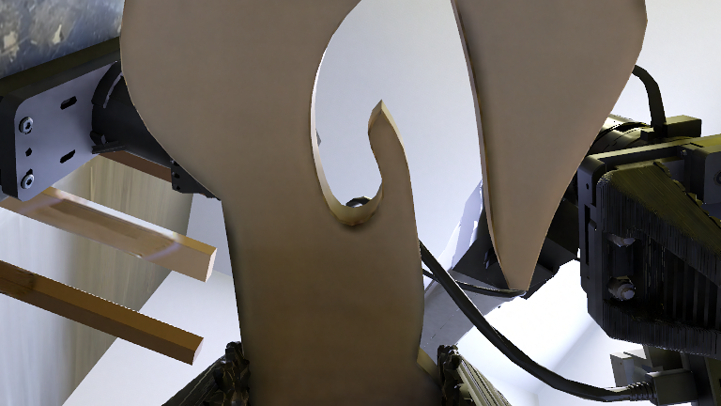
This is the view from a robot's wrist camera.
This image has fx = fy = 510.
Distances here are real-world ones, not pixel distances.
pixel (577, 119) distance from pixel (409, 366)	4.7 cm
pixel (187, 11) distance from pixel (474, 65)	3.6 cm
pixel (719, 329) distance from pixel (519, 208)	12.8 cm
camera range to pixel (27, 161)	30.4 cm
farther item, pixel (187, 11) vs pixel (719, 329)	pixel (719, 329)
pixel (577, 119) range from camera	6.6 cm
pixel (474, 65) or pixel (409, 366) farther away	pixel (409, 366)
